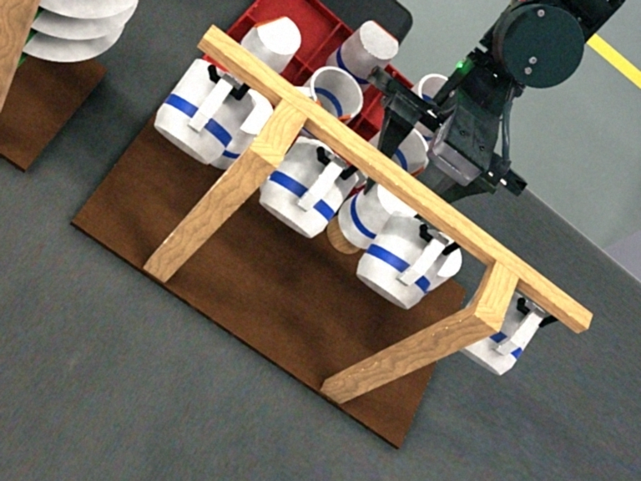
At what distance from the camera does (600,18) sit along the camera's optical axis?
2.549 ft

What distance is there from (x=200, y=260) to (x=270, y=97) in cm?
22.9

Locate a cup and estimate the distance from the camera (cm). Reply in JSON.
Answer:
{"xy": [189, 127], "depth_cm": 65.7}

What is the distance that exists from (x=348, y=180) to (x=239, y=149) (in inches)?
6.51

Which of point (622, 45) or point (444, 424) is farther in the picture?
point (622, 45)

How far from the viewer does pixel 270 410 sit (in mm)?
798

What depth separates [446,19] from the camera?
2.342 metres

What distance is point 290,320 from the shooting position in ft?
2.718

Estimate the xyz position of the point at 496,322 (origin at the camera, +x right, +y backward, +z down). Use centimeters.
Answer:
(12.0, -63.2, 5.6)

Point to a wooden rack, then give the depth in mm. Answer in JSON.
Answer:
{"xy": [335, 350], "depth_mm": 838}

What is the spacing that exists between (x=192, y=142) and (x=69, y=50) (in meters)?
0.134

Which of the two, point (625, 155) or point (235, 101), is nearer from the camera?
point (235, 101)

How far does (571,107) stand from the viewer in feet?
8.007

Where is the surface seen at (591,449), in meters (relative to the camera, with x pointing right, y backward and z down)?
(0.276, -0.945, 0.213)

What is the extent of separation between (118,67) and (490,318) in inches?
16.92

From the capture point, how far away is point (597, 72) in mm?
2543

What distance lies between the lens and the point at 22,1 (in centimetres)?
60.1

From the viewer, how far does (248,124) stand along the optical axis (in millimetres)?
803

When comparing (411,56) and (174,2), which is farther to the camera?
(411,56)
